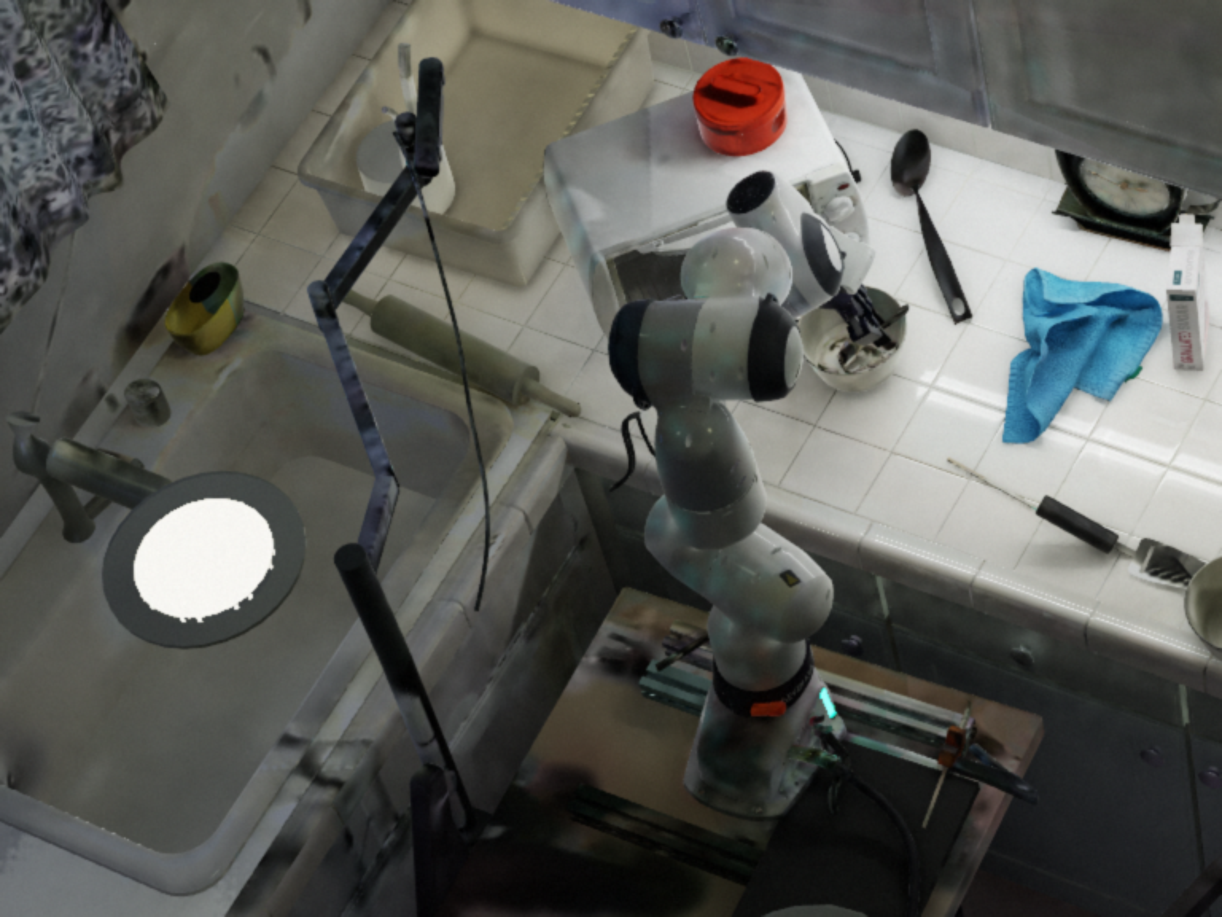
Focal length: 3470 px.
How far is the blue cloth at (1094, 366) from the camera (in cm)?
440.9
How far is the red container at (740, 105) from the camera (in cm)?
469.9
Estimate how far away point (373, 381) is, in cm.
465.3
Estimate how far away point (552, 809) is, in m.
4.370
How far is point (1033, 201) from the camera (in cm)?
461.9
